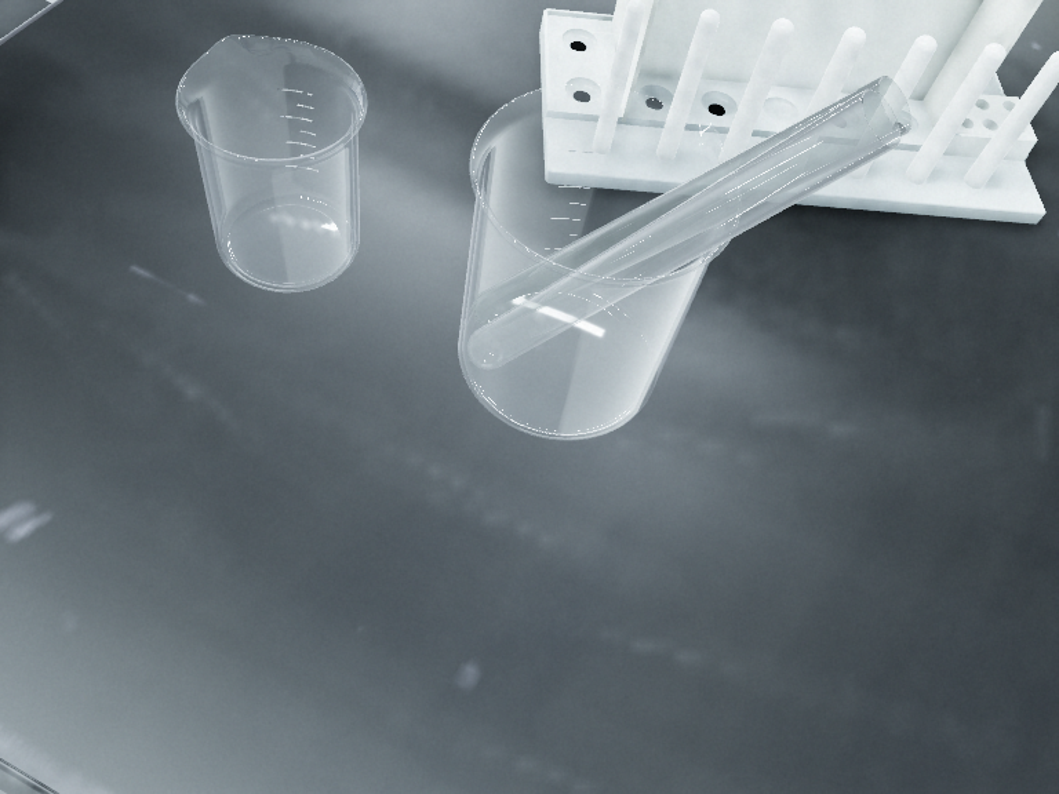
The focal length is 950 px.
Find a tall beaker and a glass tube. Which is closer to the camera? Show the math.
Tall beaker: at (549, 160), depth ≈ 30.2 cm
Glass tube: at (677, 244), depth ≈ 24.9 cm
Comparison: 24.9 < 30.2
Closer: glass tube
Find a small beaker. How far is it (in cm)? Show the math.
Pixel: (268, 93)
Opposite edges: (260, 287), (275, 37)
Size in the image = √((275 - 260)² + (287 - 37)²) = 250 px
Actual size ≈ 8.3 cm
Depth = focal length × actual size / size in the image = 950 × 8.3 / 250 = 31.5 cm
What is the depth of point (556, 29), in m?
0.42
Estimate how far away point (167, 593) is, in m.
0.28
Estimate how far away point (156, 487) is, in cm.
29.2
